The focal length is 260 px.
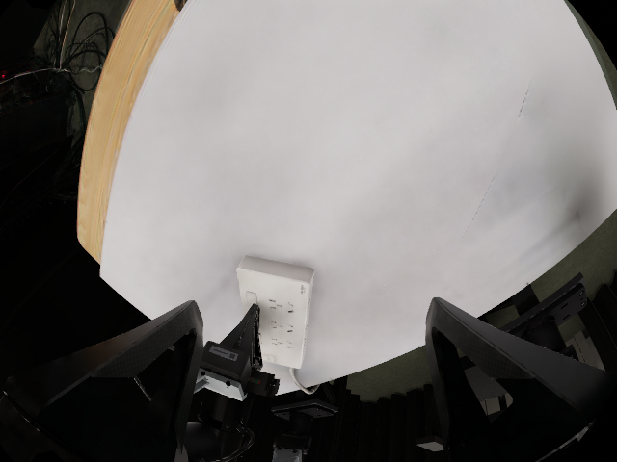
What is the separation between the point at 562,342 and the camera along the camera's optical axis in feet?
0.715

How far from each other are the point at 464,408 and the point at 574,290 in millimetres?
380

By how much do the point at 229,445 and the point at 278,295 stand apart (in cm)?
18.8

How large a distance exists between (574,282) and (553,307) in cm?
5.1

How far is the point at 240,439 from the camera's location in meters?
0.217

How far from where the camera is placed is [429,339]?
0.293ft

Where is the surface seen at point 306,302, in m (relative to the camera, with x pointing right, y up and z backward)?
(-0.003, -0.084, -0.293)

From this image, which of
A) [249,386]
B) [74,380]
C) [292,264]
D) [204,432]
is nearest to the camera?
[74,380]

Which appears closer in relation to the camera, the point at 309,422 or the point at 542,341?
the point at 542,341

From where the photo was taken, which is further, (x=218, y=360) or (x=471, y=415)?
(x=218, y=360)

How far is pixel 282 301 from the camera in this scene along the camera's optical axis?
300mm

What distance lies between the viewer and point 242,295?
31.0cm

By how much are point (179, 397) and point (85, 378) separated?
45mm

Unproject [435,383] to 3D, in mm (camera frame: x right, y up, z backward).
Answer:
(48, -58, -79)

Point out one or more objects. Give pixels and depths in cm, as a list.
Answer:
- white power strip (279, 322): 32.6 cm

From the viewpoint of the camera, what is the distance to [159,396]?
0.072m

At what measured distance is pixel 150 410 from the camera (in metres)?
0.068

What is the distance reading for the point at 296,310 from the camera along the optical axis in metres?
0.305
